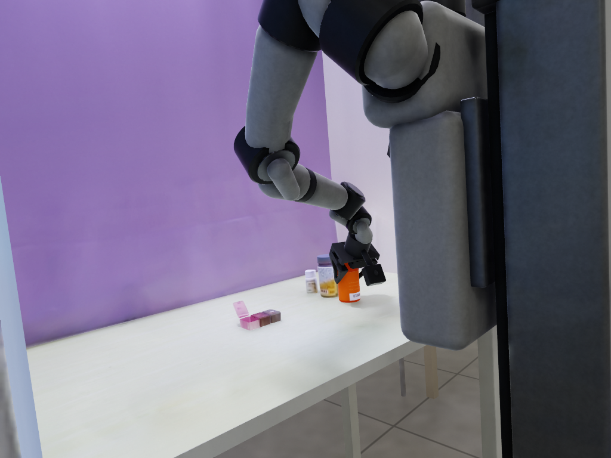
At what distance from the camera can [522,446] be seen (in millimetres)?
510

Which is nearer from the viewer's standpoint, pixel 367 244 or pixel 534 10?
pixel 534 10

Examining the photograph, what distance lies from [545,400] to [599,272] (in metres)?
0.157

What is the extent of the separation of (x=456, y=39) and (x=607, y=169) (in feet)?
0.704

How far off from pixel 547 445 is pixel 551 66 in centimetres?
41.1

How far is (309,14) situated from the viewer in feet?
1.534

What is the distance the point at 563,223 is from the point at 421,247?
0.151 meters

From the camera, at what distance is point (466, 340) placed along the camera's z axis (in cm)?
52.0

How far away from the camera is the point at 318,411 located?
2.004 m

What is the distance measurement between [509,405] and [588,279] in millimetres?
184

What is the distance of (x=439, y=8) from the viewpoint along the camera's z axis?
48.4 cm

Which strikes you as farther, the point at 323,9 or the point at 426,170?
the point at 426,170

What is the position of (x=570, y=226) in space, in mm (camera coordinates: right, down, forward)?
(271, -3, 448)

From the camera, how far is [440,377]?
2.241 meters

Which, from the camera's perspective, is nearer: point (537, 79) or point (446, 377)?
point (537, 79)

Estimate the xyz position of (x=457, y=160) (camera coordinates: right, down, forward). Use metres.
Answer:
(0.173, -0.078, 0.498)

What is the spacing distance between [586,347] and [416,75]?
0.338m

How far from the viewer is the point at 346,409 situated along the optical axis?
1.499m

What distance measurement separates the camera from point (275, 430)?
1.871m

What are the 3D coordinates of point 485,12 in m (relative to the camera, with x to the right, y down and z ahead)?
(0.205, -0.247, 0.498)

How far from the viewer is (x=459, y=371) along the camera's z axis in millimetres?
2291

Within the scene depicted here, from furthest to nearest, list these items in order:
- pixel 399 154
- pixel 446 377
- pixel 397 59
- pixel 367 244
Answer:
pixel 446 377 → pixel 367 244 → pixel 399 154 → pixel 397 59

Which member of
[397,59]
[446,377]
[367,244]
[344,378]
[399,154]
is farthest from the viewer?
[446,377]
